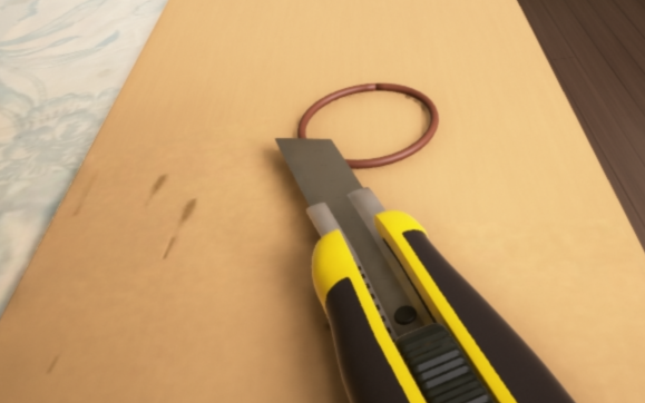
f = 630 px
Tell me how far into the scene the reddish-brown ring seen at (x=354, y=89) sits, measured from the camera. Round it. Use a full sentence.
The reddish-brown ring seen at (x=354, y=89) appears at a camera distance of 26 cm.
depth of pixel (x=107, y=336)
Round it. Tell me briefly.
The depth of pixel (x=107, y=336) is 19 cm.
Pixel (x=570, y=170) is less than 15 cm from camera, true?
No
From the camera's point of view, how much farther is pixel (x=349, y=97) than pixel (x=164, y=214)? Round it. Use a full sentence.
The depth offset of pixel (x=349, y=97) relative to pixel (x=164, y=214) is 4 cm.
From the camera's point of view, is pixel (x=163, y=393) more than 8 cm away?
Yes
Order pixel (x=75, y=139) and pixel (x=224, y=361) by distance to the camera: which is closest? Use a full sentence.
Of pixel (x=75, y=139) and pixel (x=224, y=361), the one in front from the camera's view is pixel (x=224, y=361).
Estimate the true distance between pixel (x=224, y=361) and the reddish-brown ring seen at (x=354, y=89). Round it. Use a full sentence.
The actual distance between pixel (x=224, y=361) and the reddish-brown ring seen at (x=354, y=89) is close to 13 cm.
How far off is pixel (x=75, y=139) from pixel (x=163, y=393)? Round it. Tell me briefly.
As the crow flies, pixel (x=163, y=393) to pixel (x=75, y=139) is 15 cm.
